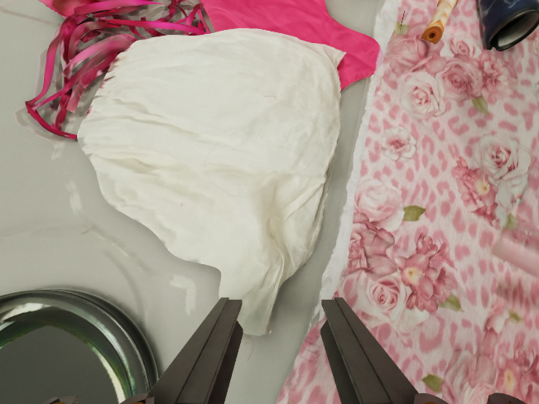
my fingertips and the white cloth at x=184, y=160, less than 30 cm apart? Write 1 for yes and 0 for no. 1
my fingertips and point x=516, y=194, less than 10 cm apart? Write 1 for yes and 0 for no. 0
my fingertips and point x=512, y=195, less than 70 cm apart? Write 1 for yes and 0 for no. 1
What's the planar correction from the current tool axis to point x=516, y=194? 24.2 cm right and 7.1 cm up
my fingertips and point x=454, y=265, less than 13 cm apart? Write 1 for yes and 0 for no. 0
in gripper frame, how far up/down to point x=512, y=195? 6.9 cm up
